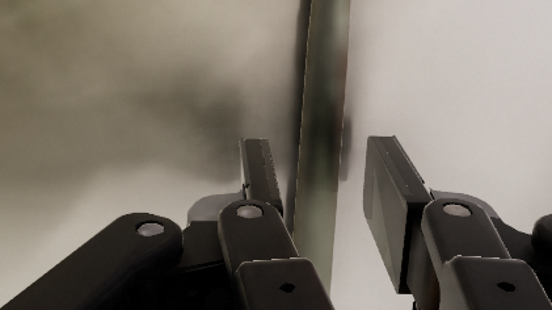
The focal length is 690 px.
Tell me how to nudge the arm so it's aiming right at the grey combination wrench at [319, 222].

Right by 0.3 cm, down by 1.7 cm.

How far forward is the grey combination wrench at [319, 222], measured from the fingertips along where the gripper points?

0.6 cm.

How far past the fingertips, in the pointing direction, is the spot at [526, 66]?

1.3 cm.

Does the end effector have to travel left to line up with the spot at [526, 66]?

No.

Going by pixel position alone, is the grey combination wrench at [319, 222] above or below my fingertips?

Below.

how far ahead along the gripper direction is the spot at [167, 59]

1.2 cm.

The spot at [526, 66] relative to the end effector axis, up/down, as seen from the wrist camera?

Up by 2.4 cm.

